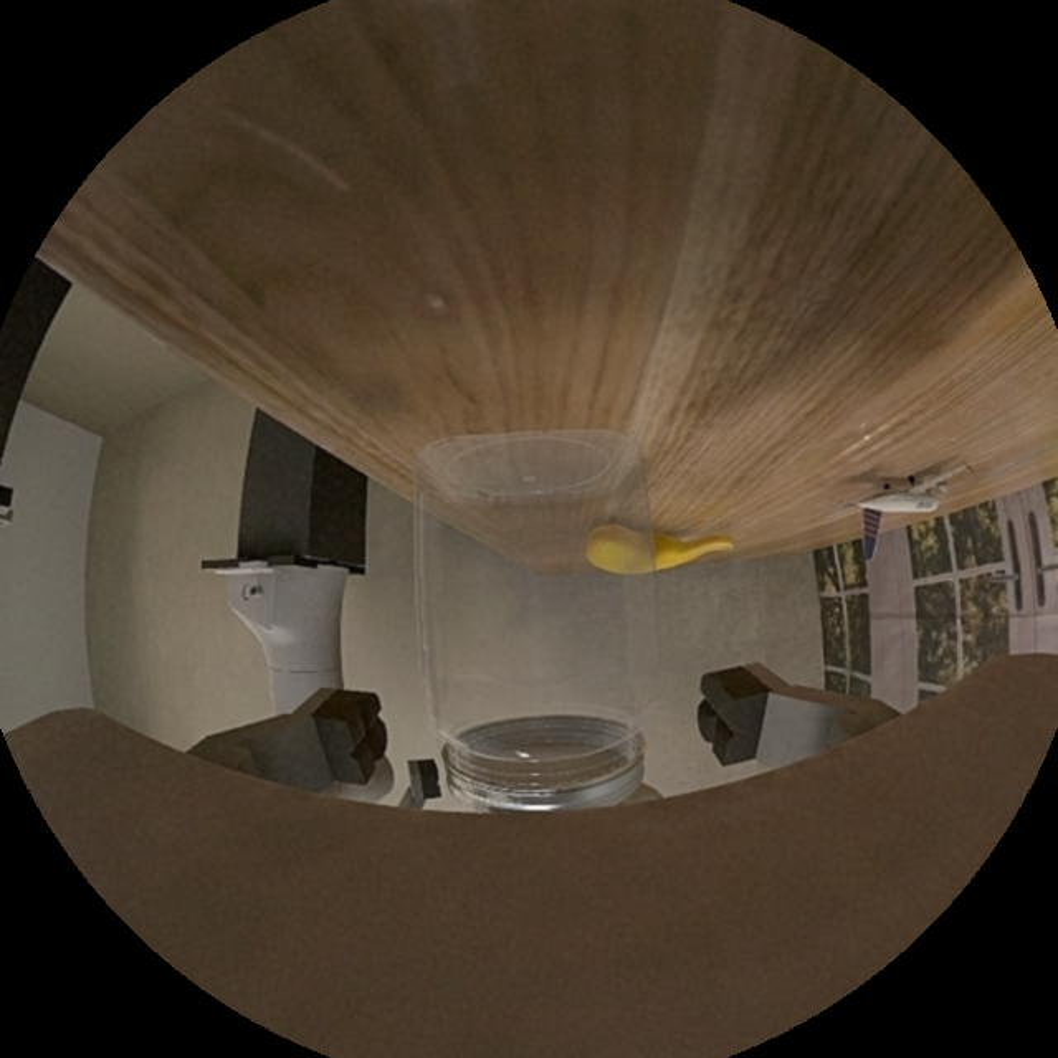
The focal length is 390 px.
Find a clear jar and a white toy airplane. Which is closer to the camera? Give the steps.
Clear jar: at (551, 662), depth ≈ 11.0 cm
White toy airplane: at (921, 498), depth ≈ 18.2 cm
Compare the depths: 11.0 < 18.2
Answer: clear jar
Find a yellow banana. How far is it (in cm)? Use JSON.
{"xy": [675, 551], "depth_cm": 34.9}
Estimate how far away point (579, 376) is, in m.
0.093
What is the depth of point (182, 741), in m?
0.966
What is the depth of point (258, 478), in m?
0.448
